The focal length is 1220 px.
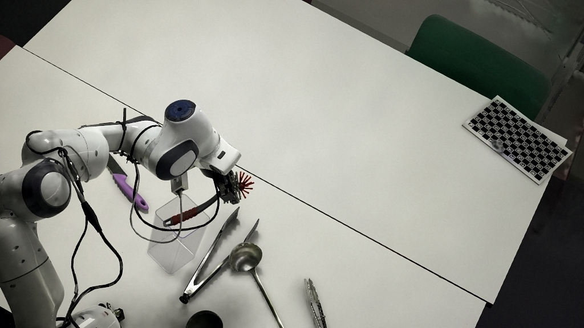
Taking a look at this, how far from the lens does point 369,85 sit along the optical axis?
374.2 centimetres

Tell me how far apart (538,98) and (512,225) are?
0.619 meters

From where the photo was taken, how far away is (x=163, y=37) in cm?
364.9

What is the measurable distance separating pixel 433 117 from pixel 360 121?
243 mm

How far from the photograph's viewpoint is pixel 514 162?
3677 mm

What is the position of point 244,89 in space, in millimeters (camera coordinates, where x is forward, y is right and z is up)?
(3596, -140, 220)

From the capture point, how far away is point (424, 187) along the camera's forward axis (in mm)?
3525

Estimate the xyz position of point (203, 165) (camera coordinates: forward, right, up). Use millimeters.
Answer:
(2791, -201, -3)

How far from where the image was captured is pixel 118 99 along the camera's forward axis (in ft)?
11.296

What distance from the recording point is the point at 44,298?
2.383m

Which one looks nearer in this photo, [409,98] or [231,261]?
[231,261]

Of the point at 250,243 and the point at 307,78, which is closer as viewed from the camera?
the point at 250,243

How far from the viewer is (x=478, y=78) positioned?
4.063 m

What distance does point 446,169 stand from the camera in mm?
3594

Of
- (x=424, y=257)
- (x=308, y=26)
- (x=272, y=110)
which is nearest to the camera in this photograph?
(x=424, y=257)

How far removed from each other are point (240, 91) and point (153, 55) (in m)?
0.278

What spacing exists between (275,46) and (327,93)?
0.747 ft

